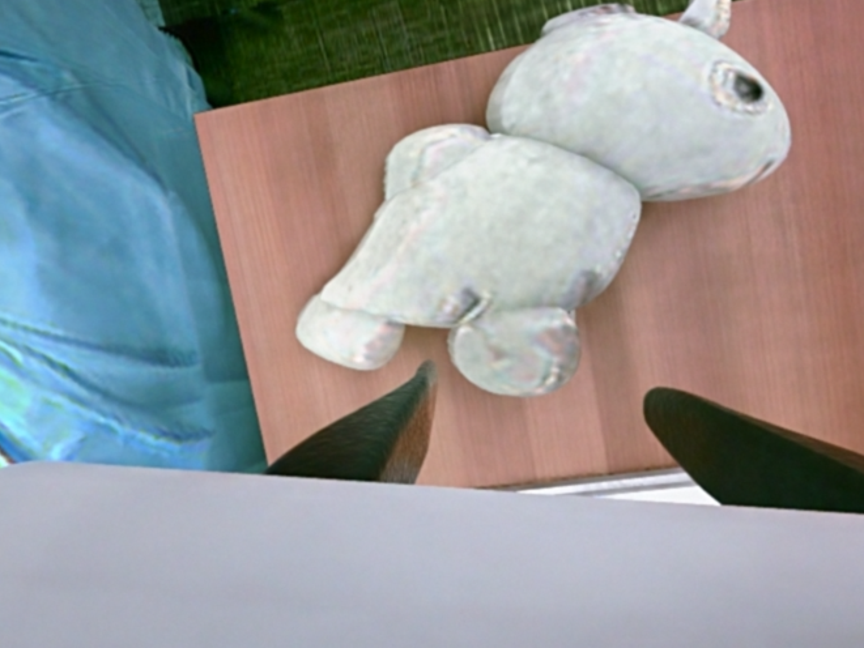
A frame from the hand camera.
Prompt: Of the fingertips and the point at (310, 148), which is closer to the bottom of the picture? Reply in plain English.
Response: The fingertips are nearer the bottom of the picture than the point at (310, 148).

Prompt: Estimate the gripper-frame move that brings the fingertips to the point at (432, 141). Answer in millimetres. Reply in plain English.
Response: The hand-frame displacement from the fingertips to the point at (432, 141) is 48 mm to the left, 109 mm up and 39 mm forward.

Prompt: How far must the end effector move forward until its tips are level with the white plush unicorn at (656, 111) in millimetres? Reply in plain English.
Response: Measured along the approach axis, the fingertips are short of the white plush unicorn by 6 mm.

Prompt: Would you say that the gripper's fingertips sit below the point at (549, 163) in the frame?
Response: Yes.

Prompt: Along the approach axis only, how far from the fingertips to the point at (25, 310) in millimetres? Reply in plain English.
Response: The forward offset of the point at (25, 310) from the gripper's fingertips along the gripper's pointing direction is 114 mm.

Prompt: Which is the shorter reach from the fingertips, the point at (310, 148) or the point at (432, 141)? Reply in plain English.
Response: In the comparison of the point at (310, 148) and the point at (432, 141), the gripper's nearest is the point at (432, 141).

